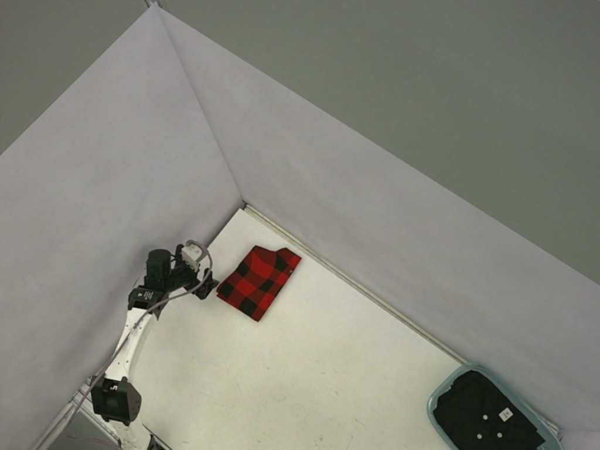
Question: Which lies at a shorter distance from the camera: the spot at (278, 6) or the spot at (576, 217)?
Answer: The spot at (576, 217)

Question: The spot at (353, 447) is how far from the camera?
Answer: 1.58 meters

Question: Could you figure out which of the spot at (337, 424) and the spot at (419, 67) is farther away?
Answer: The spot at (419, 67)

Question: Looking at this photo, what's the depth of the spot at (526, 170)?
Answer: 2.60 meters

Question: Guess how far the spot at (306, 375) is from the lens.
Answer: 1.65 meters

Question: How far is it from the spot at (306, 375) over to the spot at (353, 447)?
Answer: 0.24 meters

